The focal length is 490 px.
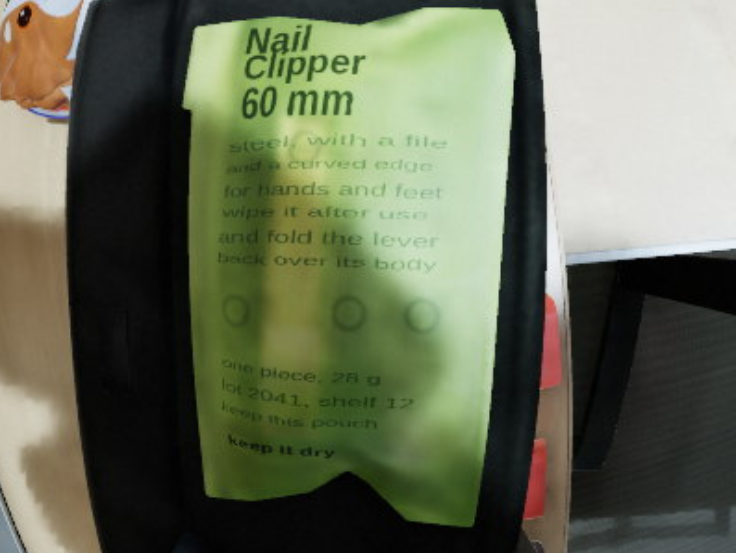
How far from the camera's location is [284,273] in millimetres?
80

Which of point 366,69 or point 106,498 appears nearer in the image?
point 366,69

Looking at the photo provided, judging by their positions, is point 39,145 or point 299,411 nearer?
point 299,411

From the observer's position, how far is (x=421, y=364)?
0.264ft

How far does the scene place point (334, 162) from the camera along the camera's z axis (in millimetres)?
78

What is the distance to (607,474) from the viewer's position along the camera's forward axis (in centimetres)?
104.8

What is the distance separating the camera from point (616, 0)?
283 millimetres

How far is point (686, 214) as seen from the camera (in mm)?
297

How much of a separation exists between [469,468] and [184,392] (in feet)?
0.195

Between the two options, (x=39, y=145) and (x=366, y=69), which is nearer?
(x=366, y=69)

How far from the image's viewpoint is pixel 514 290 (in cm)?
8.9

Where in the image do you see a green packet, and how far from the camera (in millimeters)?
[371, 141], 77 millimeters

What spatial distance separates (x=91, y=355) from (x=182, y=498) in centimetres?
3.9

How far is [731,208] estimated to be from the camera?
0.297 metres

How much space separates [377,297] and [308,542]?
0.058m

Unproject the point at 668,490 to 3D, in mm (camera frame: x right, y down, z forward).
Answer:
(819, 576, 1060)

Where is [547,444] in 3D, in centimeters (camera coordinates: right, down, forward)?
(9.6, 8.9, 23.7)

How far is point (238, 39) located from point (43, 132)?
0.206 m
